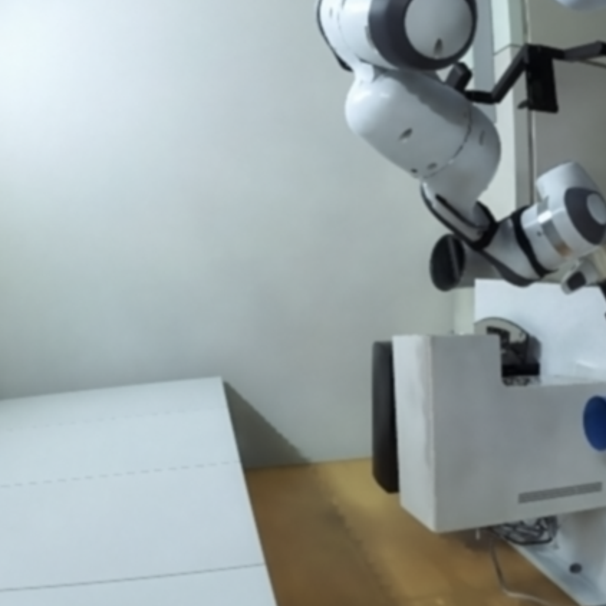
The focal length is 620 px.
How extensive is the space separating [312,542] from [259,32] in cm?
159.4

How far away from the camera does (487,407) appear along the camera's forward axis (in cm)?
96.4

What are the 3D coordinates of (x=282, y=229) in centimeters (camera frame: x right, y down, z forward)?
(-6.8, -24.1, 200.4)

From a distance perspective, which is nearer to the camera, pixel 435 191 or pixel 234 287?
pixel 435 191

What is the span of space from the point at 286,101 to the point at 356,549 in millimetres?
1403

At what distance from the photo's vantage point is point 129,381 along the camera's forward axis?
1.947 metres

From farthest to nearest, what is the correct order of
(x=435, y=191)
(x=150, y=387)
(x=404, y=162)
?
(x=150, y=387) → (x=435, y=191) → (x=404, y=162)

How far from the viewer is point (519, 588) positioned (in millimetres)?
1124

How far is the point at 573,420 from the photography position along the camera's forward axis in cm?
98.9

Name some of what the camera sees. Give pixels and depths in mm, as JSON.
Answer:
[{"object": "dispenser", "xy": [471, 447], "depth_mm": 956}, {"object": "blue cup", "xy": [602, 417], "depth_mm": 898}]

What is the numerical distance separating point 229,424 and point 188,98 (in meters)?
1.122

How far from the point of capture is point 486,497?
0.956 m

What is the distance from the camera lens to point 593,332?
1101 mm

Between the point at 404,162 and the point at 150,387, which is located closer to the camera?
the point at 404,162

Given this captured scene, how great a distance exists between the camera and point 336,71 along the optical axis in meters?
2.005

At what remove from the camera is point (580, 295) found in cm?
114.5

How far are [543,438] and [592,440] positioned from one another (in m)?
0.109

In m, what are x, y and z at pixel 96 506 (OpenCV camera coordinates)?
(-0.328, 0.304, 0.893)
